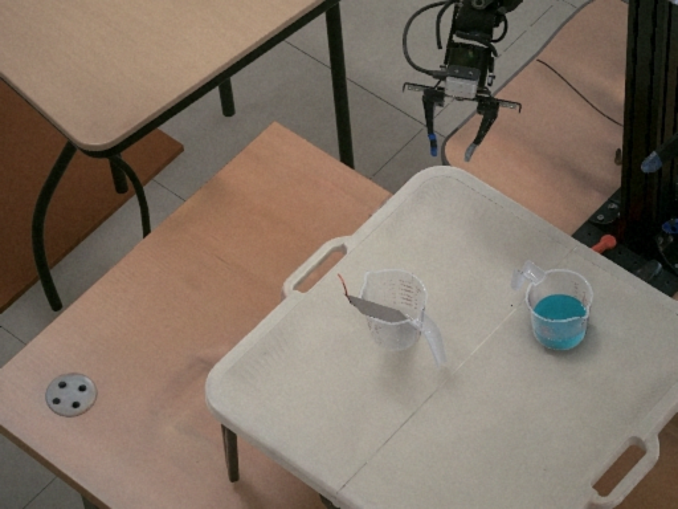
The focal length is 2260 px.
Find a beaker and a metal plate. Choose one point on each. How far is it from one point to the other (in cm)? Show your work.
Beaker: at (562, 298), depth ≈ 317.1 cm
Metal plate: at (375, 313), depth ≈ 311.1 cm
Difference in the image plane ≈ 26.4 cm
Depth difference = 317.1 − 311.1 = 6.0 cm
Distance = √(difference in the image plane² + depth difference²) = √(26.4² + 6.0²) = 27.1 cm
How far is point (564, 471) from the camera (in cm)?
303.8
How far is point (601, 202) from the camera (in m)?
3.58
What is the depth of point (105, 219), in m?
4.58
